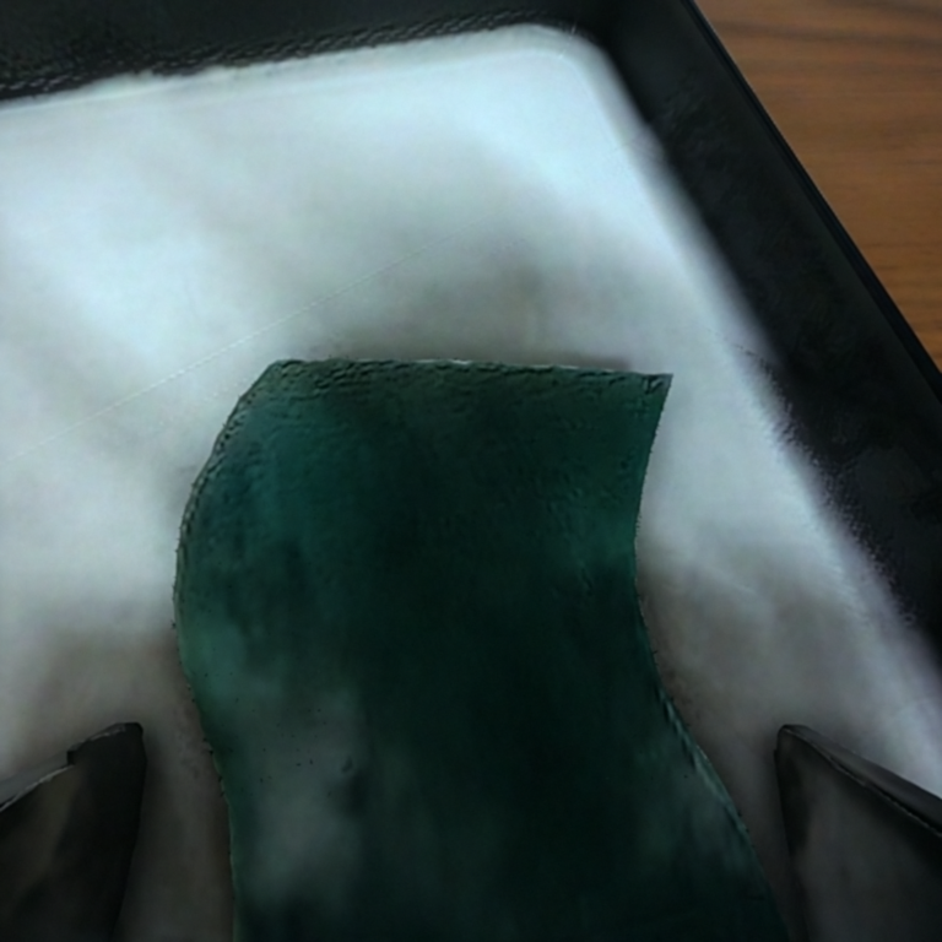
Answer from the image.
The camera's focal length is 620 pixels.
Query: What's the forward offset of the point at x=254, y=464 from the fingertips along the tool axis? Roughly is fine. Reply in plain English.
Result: Along the gripper's pointing direction, the point at x=254, y=464 lies ahead of the fingertips by 1 cm.
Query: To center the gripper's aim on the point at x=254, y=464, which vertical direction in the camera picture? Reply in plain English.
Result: To be aimed dead at the point at x=254, y=464, I should move in my camera view up.
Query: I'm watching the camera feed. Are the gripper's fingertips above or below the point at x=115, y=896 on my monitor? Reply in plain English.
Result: The gripper's fingertips appear above the point at x=115, y=896 in the photo.
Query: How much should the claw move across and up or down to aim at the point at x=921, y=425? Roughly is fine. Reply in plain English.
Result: Centering the claw on the point at x=921, y=425 means moving it 7 cm to the right and 5 cm up.
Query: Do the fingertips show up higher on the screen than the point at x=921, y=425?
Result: No.
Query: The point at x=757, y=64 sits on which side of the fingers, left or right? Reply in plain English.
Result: Relative to the end effector, the point at x=757, y=64 falls on the right.
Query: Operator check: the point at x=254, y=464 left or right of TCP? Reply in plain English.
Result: The point at x=254, y=464 is positioned to the gripper's left.
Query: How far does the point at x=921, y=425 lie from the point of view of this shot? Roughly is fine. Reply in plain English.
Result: The point at x=921, y=425 sits 9 cm from the camera.
